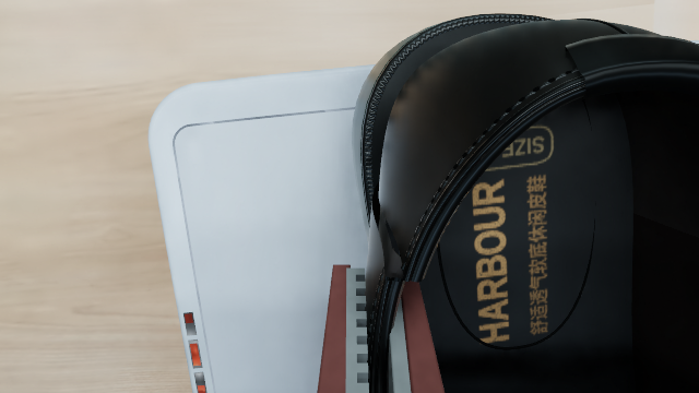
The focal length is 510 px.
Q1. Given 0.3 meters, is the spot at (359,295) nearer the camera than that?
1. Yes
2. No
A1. 1

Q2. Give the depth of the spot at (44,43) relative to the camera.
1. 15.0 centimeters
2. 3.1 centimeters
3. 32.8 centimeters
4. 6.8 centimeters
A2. 3

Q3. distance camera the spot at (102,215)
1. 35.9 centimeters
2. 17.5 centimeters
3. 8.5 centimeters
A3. 1

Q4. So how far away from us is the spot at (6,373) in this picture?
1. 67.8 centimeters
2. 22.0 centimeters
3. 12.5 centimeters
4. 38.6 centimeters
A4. 4

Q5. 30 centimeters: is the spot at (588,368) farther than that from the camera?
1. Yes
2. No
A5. 2

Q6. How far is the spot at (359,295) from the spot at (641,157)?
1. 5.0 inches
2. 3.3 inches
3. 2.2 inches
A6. 2

